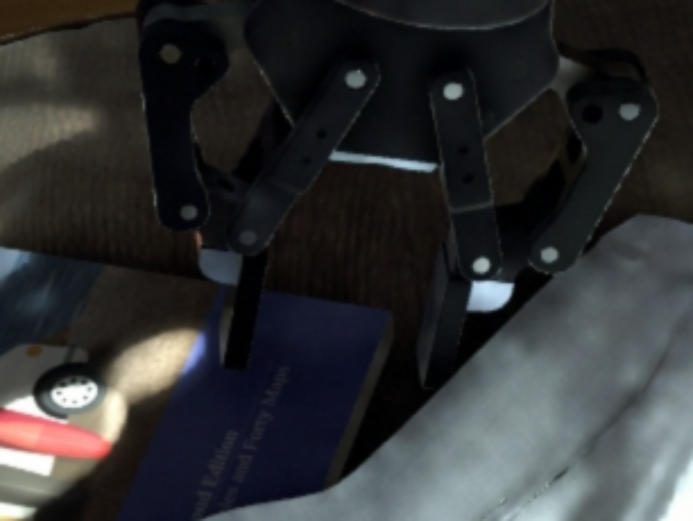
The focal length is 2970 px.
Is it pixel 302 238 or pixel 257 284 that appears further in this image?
pixel 302 238

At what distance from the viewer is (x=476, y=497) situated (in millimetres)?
794

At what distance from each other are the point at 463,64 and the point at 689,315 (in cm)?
10.1

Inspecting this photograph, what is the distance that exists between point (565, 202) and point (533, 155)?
87 millimetres

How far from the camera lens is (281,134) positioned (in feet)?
2.618

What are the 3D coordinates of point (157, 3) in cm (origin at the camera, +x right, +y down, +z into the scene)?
(-5.0, -6.8, 78.1)

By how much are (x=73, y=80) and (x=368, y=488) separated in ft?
0.661

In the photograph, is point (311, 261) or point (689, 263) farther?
point (311, 261)

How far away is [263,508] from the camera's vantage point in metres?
0.797

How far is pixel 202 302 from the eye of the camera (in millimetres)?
862

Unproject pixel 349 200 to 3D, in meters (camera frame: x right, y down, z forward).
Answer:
(0.001, -0.018, 0.890)

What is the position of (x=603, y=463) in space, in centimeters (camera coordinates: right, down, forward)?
(6.9, 5.4, 79.8)

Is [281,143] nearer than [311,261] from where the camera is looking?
Yes

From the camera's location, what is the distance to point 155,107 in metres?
0.775

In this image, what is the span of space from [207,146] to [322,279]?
5.4 cm

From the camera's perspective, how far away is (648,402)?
802 mm

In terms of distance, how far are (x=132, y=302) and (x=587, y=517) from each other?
15.7 cm

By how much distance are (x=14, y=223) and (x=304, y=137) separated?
15.4cm

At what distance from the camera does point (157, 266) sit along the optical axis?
89.3cm

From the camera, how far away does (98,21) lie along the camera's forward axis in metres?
0.960

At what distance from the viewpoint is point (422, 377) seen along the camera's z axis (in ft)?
2.736
